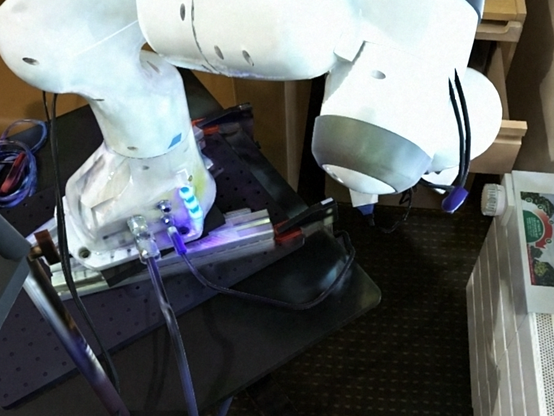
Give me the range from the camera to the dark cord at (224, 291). 91.0 cm
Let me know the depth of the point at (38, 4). 64.3 cm
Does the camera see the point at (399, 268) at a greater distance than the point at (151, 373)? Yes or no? yes
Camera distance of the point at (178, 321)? 93.8 cm
